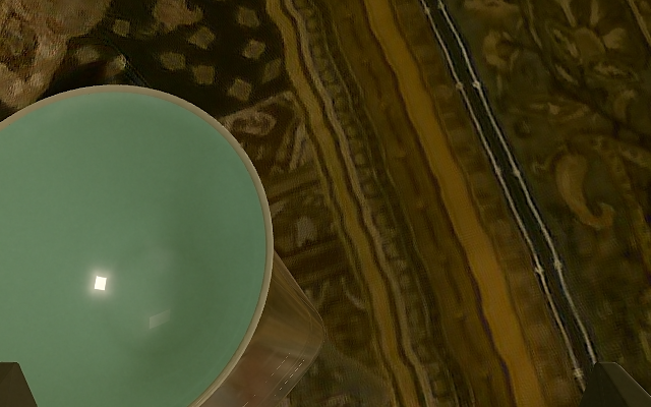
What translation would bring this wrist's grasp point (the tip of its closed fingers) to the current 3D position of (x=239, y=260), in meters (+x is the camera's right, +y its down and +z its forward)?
(-0.018, -0.015, 0.062)

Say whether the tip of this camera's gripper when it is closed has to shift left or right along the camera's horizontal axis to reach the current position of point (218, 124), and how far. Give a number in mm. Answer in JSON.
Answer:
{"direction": "left", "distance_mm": 21}

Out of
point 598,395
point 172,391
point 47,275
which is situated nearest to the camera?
point 598,395

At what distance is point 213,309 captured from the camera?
0.198 meters

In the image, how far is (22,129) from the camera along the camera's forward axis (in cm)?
17.6

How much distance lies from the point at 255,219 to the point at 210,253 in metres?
0.043

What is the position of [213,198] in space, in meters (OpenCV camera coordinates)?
(-0.028, -0.001, 0.186)

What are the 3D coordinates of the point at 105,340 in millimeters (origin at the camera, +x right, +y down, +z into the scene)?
(-59, 37, 199)

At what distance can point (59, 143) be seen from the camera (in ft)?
0.598

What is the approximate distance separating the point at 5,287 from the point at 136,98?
0.191 ft

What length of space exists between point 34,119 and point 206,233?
5.2cm

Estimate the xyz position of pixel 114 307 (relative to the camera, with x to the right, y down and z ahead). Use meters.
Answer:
(-0.058, 0.029, 0.204)

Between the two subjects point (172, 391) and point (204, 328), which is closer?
point (172, 391)

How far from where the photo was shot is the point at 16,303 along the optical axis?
0.185 m

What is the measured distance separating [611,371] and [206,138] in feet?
0.328

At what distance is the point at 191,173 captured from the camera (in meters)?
0.185

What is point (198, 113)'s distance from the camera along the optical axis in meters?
0.168

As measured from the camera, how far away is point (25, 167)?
0.597ft

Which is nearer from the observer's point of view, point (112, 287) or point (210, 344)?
point (210, 344)

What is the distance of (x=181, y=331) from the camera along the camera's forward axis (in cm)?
20.0

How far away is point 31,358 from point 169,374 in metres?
0.033

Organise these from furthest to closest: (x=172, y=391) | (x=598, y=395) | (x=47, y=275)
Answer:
1. (x=47, y=275)
2. (x=172, y=391)
3. (x=598, y=395)

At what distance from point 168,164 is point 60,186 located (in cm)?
2.9

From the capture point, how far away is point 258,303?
152mm

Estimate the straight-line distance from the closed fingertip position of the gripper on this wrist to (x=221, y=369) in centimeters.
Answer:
3.6

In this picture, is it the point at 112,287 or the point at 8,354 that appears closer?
the point at 8,354
